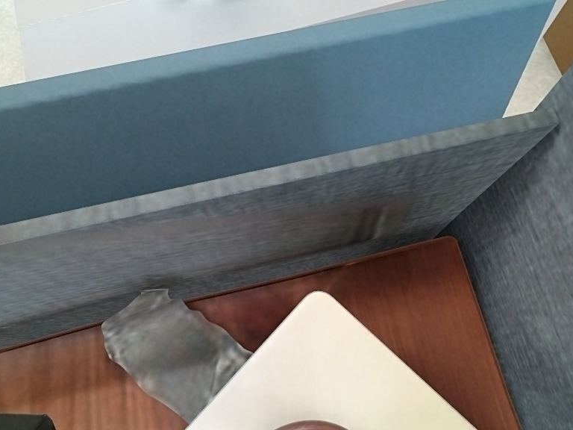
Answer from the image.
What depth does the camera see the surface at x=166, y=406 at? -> Approx. 10.3 inches
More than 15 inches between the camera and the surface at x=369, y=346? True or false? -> False
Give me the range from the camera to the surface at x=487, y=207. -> Approx. 10.0 inches
